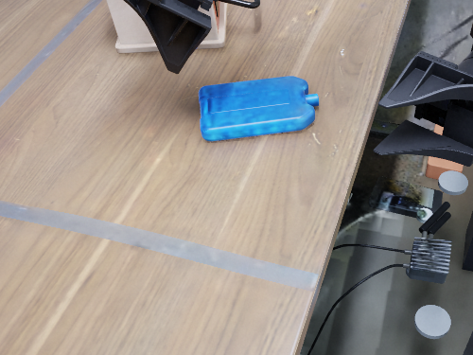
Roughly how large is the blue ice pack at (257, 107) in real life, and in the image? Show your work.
Physical size ≈ 14.2 cm
Opposite edges: (200, 114), (318, 100)
Apparent size = √((318 − 200)² + (114 − 100)²) = 119 px
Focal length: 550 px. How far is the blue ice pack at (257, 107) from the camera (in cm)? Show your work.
Depth = focal length × physical size / apparent size = 550 × 14.2 / 119 = 65.6 cm
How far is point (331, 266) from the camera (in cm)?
158.3
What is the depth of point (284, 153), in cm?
62.7
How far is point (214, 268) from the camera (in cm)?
52.9
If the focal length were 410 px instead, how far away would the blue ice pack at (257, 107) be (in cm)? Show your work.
Depth = focal length × physical size / apparent size = 410 × 14.2 / 119 = 48.9 cm
